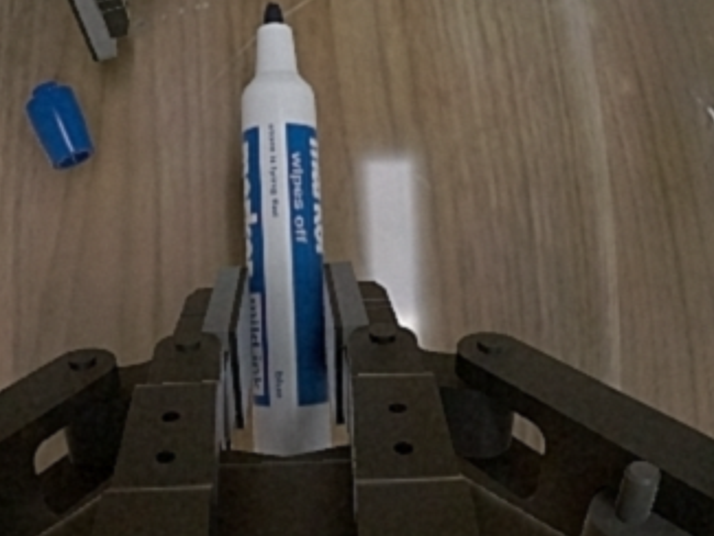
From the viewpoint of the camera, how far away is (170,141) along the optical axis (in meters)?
0.217

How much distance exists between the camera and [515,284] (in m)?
0.224

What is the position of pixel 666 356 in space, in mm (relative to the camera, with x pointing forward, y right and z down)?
(228, 113, 32)

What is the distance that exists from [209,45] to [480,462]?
17.0cm

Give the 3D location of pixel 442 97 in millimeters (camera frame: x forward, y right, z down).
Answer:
(227, 30, -58)

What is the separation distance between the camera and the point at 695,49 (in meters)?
0.239

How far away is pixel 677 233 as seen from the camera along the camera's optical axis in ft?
0.760

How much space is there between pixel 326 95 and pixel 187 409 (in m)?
0.157

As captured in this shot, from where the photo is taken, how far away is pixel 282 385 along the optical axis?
14.8 cm

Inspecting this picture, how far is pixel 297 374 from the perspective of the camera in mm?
148

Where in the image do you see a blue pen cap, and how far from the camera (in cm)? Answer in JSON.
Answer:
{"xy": [58, 139], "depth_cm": 19.7}

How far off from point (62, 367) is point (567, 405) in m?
0.082

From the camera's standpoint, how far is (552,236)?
227 mm

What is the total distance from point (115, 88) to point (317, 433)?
14.1 cm

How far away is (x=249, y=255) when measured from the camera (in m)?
0.154
